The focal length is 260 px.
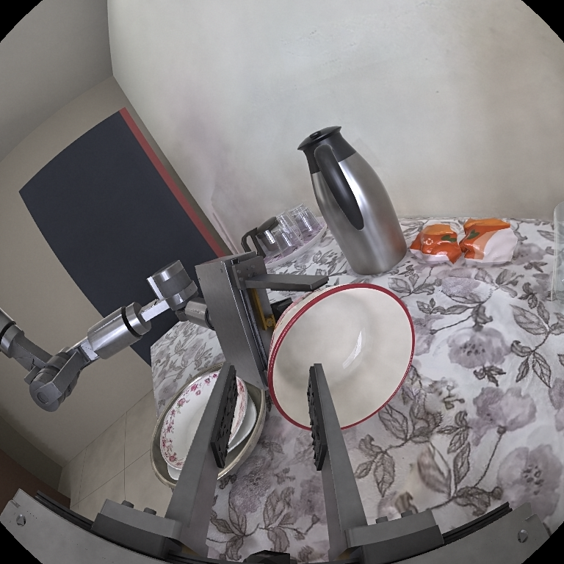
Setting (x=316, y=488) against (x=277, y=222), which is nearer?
(x=316, y=488)

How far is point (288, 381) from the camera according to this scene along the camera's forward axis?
7.84 inches

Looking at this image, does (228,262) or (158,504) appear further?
(158,504)

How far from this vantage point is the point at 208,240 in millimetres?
1009

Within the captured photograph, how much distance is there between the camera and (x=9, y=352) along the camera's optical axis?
0.27 metres

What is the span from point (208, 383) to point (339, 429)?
0.37m

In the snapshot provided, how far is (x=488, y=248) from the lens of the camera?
0.976ft

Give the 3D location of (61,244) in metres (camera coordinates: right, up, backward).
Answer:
(-0.860, 0.144, -0.724)

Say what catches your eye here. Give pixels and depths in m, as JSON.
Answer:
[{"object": "steel thermos jug", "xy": [377, 233], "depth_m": 0.405}, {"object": "upturned clear glass", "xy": [279, 233], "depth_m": 0.718}, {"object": "orange snack packet", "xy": [493, 235], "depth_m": 0.299}]

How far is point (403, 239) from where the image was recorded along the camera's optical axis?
1.440 ft

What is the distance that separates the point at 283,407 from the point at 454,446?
6.66 inches

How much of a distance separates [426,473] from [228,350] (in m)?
0.28

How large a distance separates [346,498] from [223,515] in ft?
0.90

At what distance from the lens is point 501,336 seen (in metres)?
0.21

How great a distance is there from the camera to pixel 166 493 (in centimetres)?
101.6

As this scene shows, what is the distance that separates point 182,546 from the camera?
4.2cm

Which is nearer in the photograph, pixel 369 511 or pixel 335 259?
pixel 369 511

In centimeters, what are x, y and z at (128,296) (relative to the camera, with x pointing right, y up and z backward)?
(-60.9, -5.7, -88.9)
